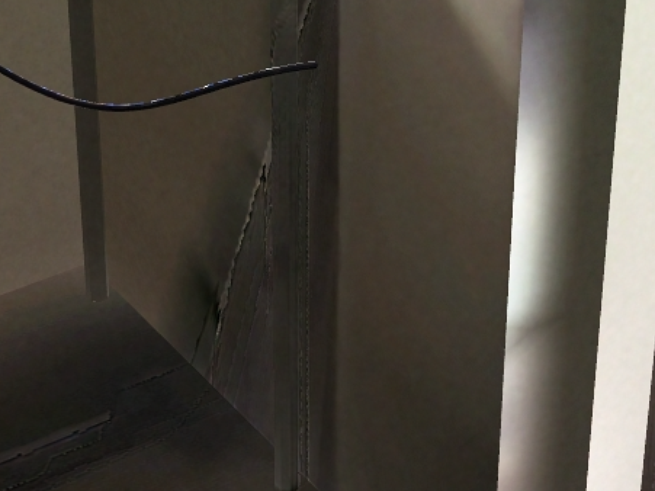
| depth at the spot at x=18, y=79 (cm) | 237 |
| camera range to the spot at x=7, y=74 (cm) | 237 |
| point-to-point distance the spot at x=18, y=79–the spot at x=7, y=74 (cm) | 1 |
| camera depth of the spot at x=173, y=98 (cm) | 226 |
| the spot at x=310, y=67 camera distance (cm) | 224 |
